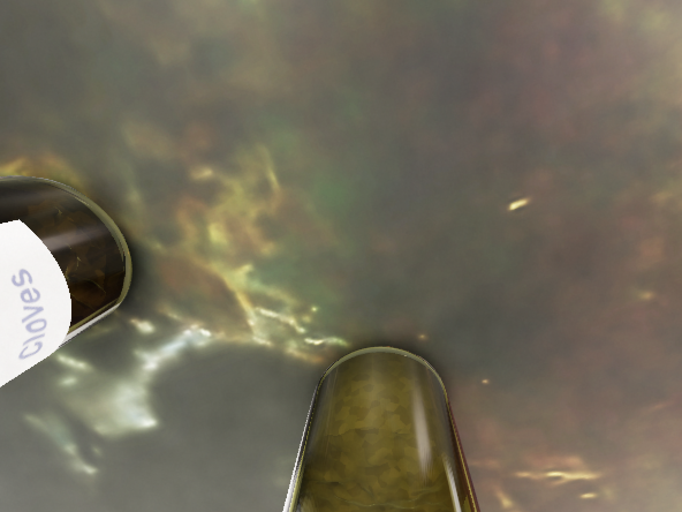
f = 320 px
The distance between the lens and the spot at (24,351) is 13 centimeters.
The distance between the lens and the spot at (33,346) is 13 centimeters.
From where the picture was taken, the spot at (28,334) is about 13 centimeters away.
